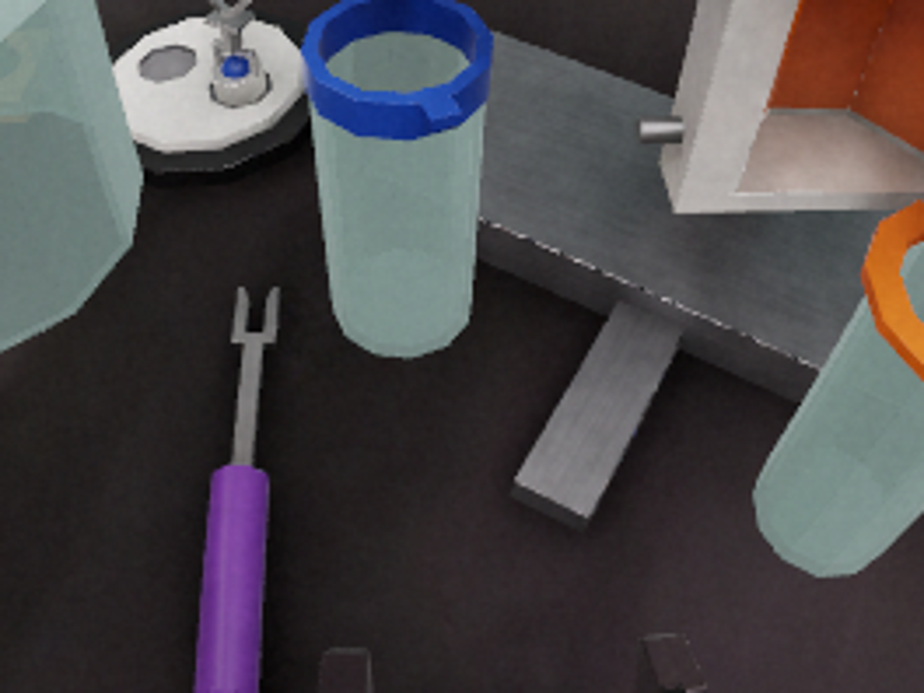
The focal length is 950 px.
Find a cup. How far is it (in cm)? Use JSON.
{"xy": [383, 208], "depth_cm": 25.2}
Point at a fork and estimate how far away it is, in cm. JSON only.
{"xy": [222, 593], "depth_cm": 23.8}
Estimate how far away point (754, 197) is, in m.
0.215
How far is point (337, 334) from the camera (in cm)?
31.2
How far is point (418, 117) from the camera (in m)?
0.225
